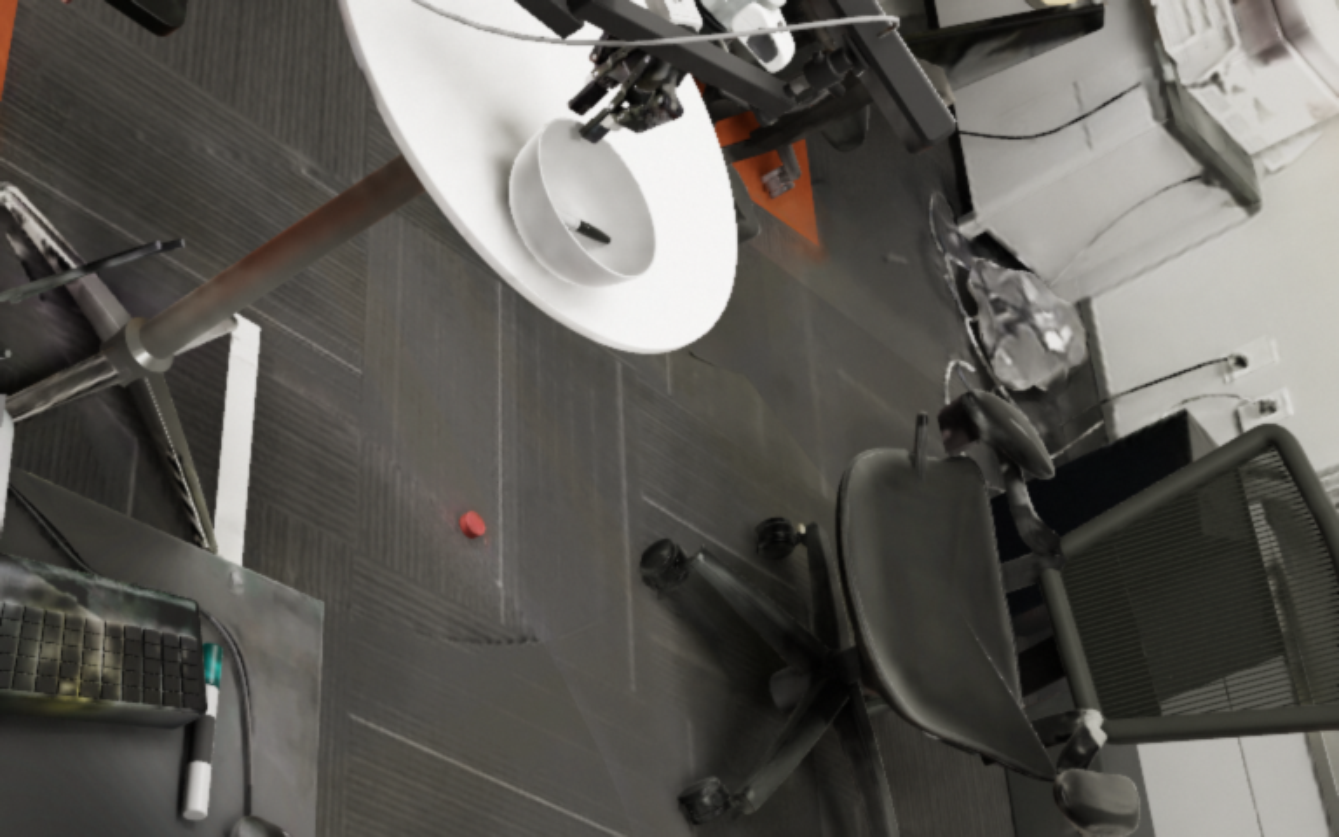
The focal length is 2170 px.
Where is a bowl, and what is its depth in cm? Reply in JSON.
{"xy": [551, 166], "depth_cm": 211.8}
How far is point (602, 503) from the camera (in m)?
3.339
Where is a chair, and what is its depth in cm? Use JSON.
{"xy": [1177, 642], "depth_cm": 319.9}
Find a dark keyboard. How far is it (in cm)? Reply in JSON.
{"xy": [53, 666], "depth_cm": 132.8}
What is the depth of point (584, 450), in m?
3.361
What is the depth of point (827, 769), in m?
3.544
